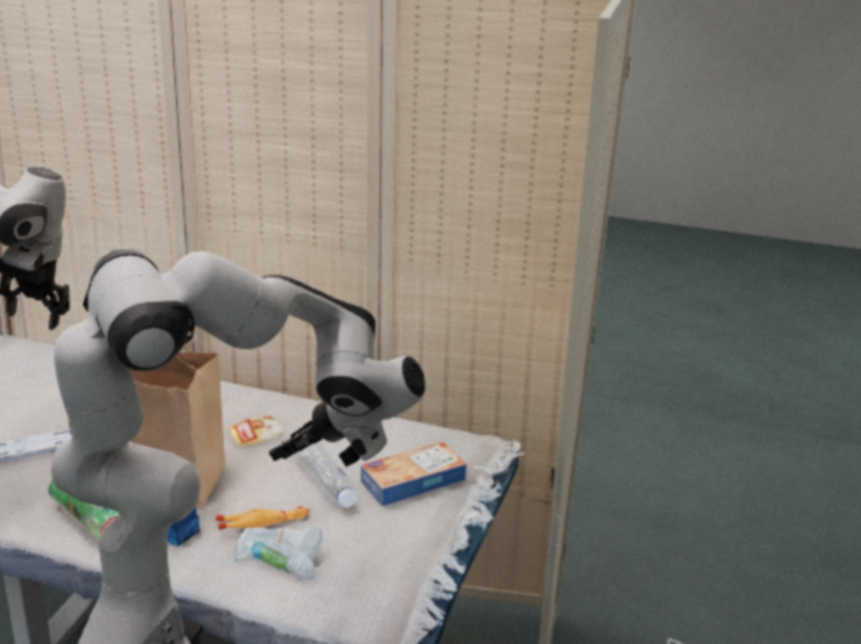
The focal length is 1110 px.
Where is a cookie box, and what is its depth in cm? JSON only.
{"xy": [393, 484], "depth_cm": 224.9}
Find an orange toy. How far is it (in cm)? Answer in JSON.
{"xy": [252, 517], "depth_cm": 217.7}
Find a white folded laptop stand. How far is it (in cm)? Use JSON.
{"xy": [29, 445], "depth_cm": 244.2}
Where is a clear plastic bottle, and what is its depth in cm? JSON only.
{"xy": [328, 477], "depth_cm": 225.9}
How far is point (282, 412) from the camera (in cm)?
258.5
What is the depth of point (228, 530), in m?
2.193
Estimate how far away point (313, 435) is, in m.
1.938
